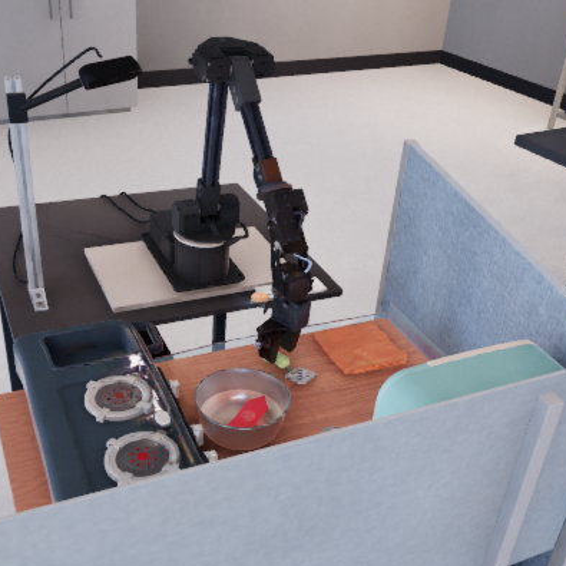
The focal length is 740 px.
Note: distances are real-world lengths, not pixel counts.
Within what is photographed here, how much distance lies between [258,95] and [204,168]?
0.187m

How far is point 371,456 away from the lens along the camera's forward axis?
26.41 inches

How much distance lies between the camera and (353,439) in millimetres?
647

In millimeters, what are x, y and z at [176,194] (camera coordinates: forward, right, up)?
(1550, -219, 184)

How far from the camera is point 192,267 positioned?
117.4 centimetres

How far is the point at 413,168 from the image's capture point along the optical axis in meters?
1.310

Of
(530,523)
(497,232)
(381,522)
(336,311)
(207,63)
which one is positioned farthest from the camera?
(336,311)

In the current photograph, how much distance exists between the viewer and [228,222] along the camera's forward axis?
3.896 feet

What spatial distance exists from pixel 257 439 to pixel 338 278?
190.8 centimetres

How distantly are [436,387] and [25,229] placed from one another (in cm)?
64.7

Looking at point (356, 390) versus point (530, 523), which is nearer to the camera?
point (530, 523)

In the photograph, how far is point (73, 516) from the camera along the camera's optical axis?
552mm

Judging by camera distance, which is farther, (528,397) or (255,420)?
(255,420)

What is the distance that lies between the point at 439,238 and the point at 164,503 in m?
0.763

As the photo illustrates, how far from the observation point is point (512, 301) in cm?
100.1

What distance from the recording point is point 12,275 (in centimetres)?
121.6

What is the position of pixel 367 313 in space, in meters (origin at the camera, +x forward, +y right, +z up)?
(2.562, 0.292, -0.104)
